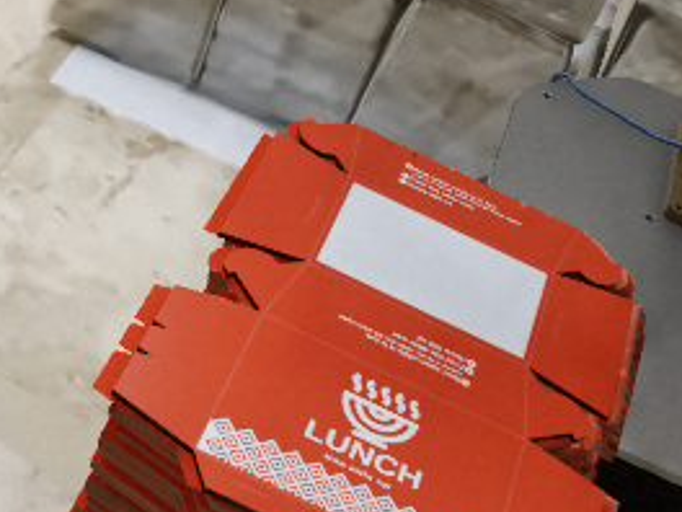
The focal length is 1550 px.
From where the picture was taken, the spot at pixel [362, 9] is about 2.06 m away.
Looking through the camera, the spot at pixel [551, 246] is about 1.21 m away.
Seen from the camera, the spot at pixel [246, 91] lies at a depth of 2.19 m.
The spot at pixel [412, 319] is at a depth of 1.10 m.
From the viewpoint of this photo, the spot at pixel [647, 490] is 1.55 m away.
